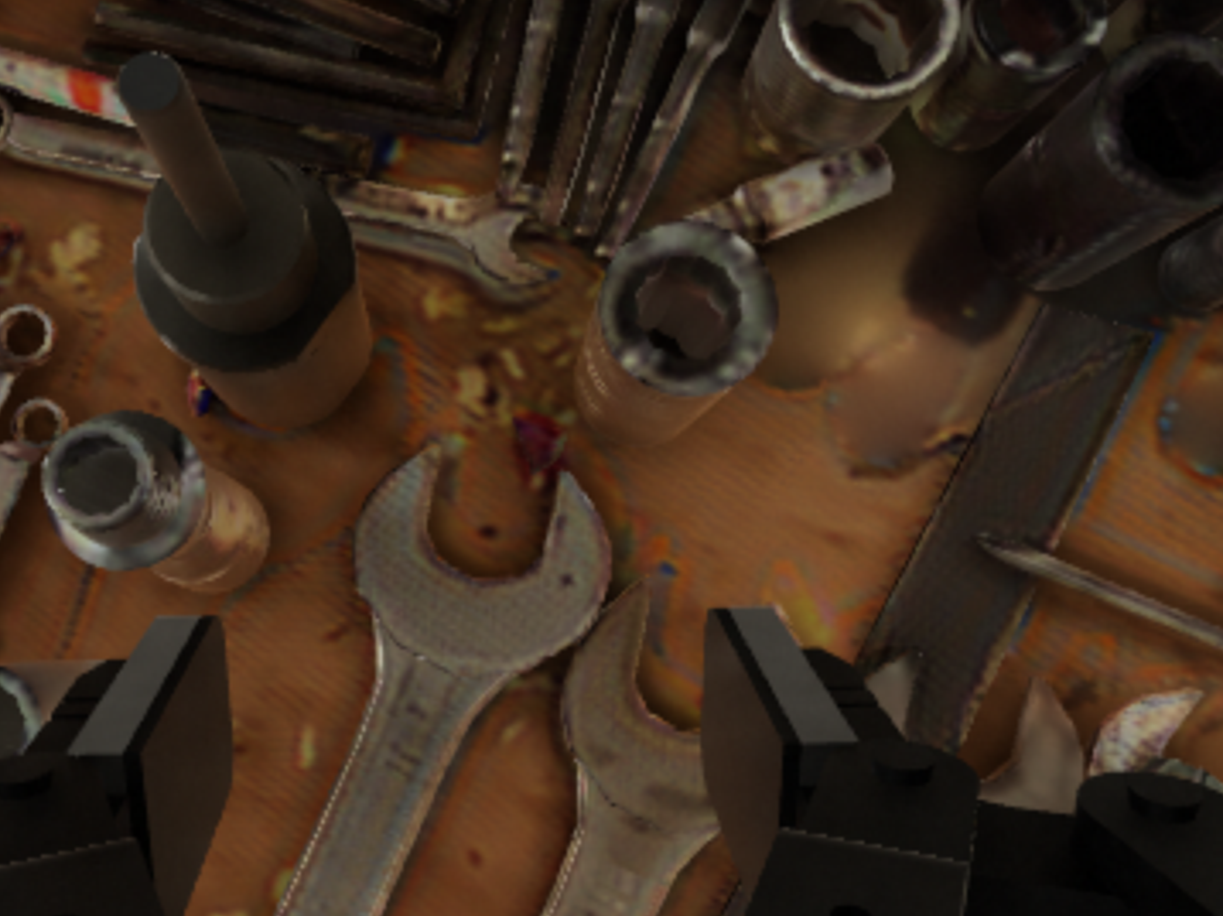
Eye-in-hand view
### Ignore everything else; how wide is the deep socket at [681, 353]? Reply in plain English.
The span of the deep socket at [681, 353] from edge to edge is 2.9 cm.

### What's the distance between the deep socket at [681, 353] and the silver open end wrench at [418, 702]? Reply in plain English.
Taking depth into account, the deep socket at [681, 353] and the silver open end wrench at [418, 702] are 9.0 cm apart.

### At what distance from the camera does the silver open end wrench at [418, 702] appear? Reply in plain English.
From where the picture was taken, the silver open end wrench at [418, 702] is about 27.5 cm away.

